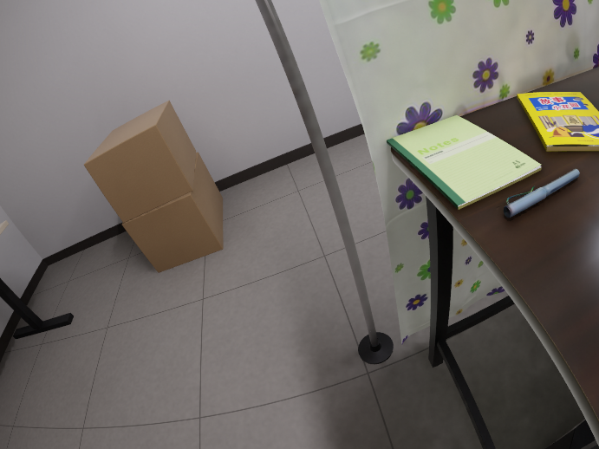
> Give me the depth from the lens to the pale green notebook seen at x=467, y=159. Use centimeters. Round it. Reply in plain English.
About 42 cm from the camera.
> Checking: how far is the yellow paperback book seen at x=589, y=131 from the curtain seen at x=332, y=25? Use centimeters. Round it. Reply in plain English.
approx 43 cm
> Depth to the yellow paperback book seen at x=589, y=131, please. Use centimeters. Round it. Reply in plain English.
Maybe 36 cm.
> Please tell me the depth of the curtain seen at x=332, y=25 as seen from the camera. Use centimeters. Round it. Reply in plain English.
Depth: 40 cm.
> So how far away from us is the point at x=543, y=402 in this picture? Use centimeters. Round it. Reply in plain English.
The point at x=543, y=402 sits about 68 cm away.
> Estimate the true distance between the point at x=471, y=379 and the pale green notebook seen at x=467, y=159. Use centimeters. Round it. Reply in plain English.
Roughly 75 cm in a straight line.
